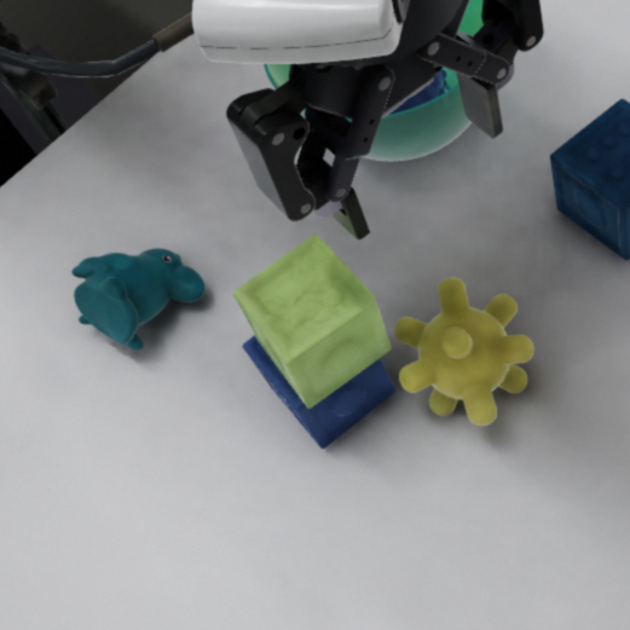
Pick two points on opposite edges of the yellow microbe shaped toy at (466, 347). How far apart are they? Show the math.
Actual span ≈ 6.5 cm
Endpoints: (432, 385), (512, 298)
Apparent span = √((512 − 432)² + (385 − 298)²) = 118 px
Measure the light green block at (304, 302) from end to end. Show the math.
Actual span ≈ 7.3 cm
Endpoints: (275, 262), (357, 374)
Apparent span = √((357 − 275)² + (374 − 262)²) = 139 px
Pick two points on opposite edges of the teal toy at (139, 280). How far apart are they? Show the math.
Actual span ≈ 6.9 cm
Endpoints: (90, 324), (172, 252)
Apparent span = √((172 − 90)² + (324 − 252)²) = 109 px
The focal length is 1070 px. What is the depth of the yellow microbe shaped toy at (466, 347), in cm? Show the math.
Depth = focal length × actual span ÷ apparent span = 1070 × 6.5 ÷ 118 = 58.9 cm
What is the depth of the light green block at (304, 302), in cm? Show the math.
Depth = focal length × actual span ÷ apparent span = 1070 × 7.3 ÷ 139 = 56.2 cm
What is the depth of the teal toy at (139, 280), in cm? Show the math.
Depth = focal length × actual span ÷ apparent span = 1070 × 6.9 ÷ 109 = 67.7 cm
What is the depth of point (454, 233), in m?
0.652
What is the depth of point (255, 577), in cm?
57.1
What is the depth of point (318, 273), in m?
0.535
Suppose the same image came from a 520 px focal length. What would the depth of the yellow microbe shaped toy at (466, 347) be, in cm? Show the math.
Depth = focal length × actual span ÷ apparent span = 520 × 6.5 ÷ 118 = 28.6 cm
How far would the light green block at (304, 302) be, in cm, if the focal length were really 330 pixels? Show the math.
Depth = focal length × actual span ÷ apparent span = 330 × 7.3 ÷ 139 = 17.3 cm
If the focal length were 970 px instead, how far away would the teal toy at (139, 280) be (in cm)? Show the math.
Depth = focal length × actual span ÷ apparent span = 970 × 6.9 ÷ 109 = 61.4 cm
